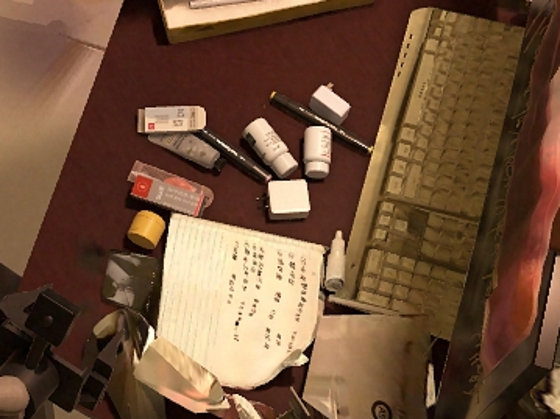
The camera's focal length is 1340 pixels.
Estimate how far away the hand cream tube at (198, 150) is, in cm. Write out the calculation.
Physical size ≈ 9.3 cm
Edge pixels: (163, 134), (226, 163)
Apparent size = √((226 - 163)² + (163 - 134)²) = 69 px
Distance from the camera = focal length × physical size / apparent size = 1340 × 9.3 / 69 = 180.6 cm
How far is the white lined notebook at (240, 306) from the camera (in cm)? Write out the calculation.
Physical size ≈ 19.4 cm
Edge pixels: (162, 289), (318, 324)
Apparent size = √((318 - 162)² + (324 - 289)²) = 160 px
Distance from the camera = focal length × physical size / apparent size = 1340 × 19.4 / 160 = 162.5 cm
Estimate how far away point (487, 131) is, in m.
1.720
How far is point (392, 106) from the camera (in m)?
1.758
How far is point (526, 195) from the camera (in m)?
1.187
